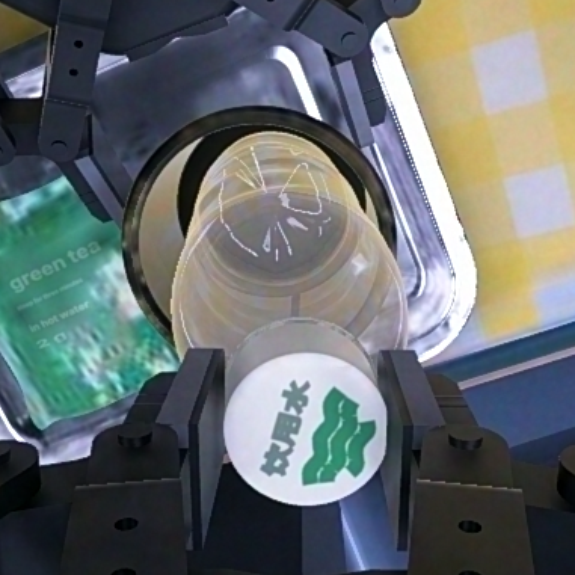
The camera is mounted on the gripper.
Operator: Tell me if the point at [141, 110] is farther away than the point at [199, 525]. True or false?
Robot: true
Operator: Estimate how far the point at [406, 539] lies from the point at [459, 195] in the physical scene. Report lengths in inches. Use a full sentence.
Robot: The vector from the point at [459, 195] to the point at [406, 539] has a length of 9.7 in.
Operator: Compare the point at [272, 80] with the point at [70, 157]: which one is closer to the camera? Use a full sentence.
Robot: Between the point at [272, 80] and the point at [70, 157], the one closer to the camera is the point at [70, 157].
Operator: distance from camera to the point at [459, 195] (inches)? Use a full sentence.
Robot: The estimated depth of the point at [459, 195] from the camera is 13.8 in.
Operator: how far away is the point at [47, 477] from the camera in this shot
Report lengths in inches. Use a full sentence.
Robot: The point at [47, 477] has a depth from the camera of 4.5 in.
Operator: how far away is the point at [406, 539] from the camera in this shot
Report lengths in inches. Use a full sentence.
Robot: The photo places the point at [406, 539] at a depth of 5.0 in.
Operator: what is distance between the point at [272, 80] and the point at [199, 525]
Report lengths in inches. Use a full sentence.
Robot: The point at [199, 525] lies at a distance from the point at [272, 80] of about 9.6 in.
